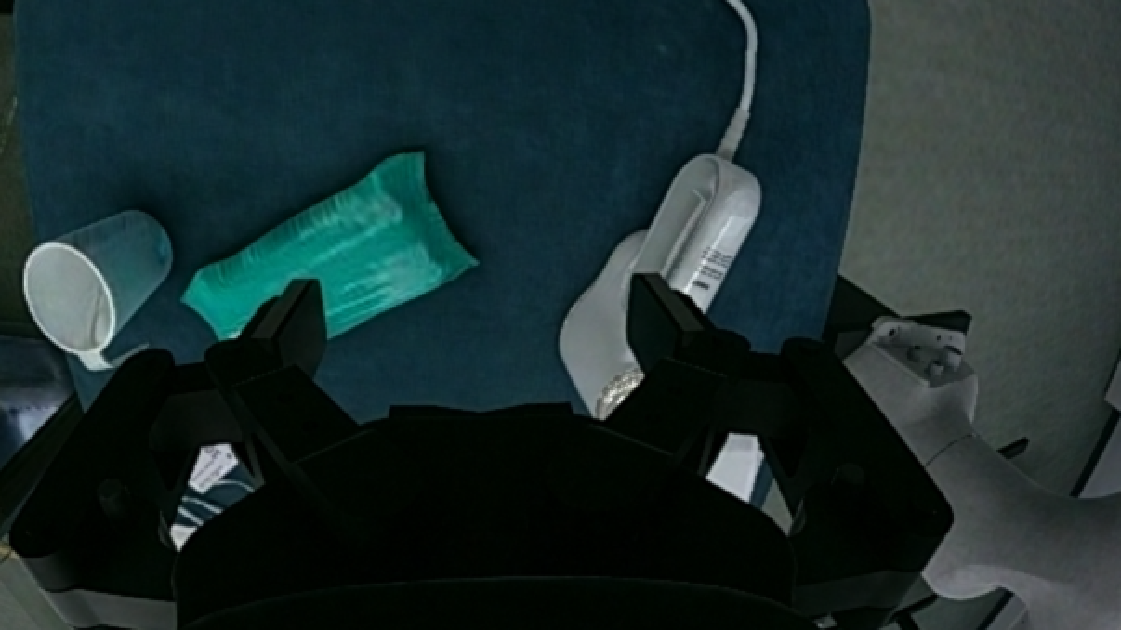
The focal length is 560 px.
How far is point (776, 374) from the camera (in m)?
0.102
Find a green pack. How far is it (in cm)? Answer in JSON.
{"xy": [374, 255], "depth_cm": 34.8}
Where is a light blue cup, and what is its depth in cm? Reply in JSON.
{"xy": [119, 274], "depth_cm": 29.8}
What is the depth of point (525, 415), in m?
0.089
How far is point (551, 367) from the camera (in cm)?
42.5
